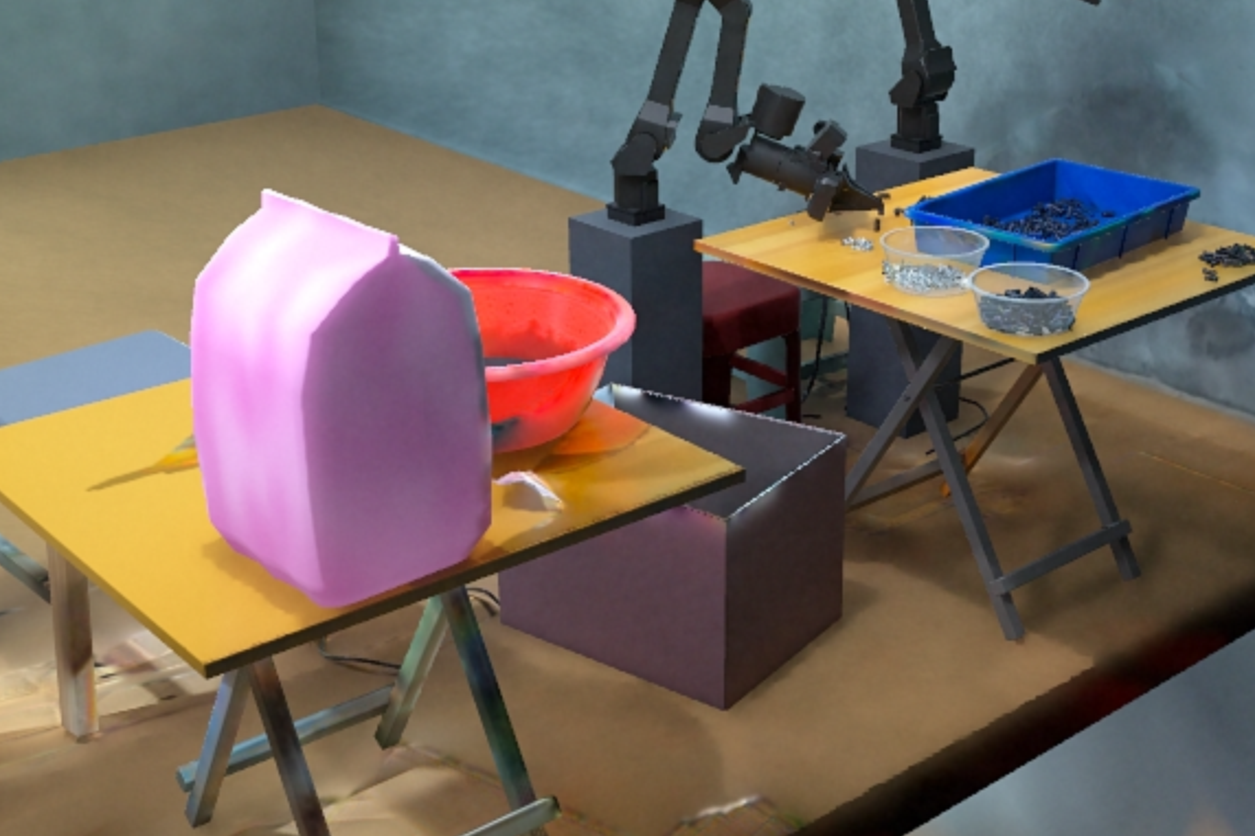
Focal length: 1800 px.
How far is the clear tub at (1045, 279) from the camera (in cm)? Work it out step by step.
Actual size ≈ 12.2 cm
Edges: (976, 300), (1081, 300)
Apparent size = 1081 - 976 = 105 px
Distance = focal length · actual size / apparent size = 1800 · 12.2 / 105 = 209.1 cm
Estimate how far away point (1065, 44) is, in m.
3.290
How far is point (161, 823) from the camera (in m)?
2.104
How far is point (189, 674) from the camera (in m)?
2.413
